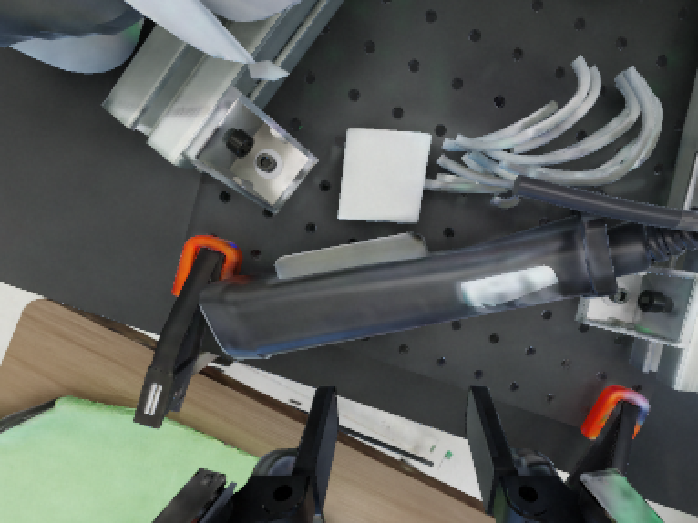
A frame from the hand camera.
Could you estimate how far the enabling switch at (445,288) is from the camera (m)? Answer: 0.16 meters
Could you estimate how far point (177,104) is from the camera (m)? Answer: 0.18 meters
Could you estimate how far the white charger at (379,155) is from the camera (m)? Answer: 0.19 meters
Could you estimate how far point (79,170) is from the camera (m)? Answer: 0.24 meters
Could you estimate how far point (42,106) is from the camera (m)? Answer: 0.24 meters
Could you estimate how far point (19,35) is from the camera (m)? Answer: 0.14 meters
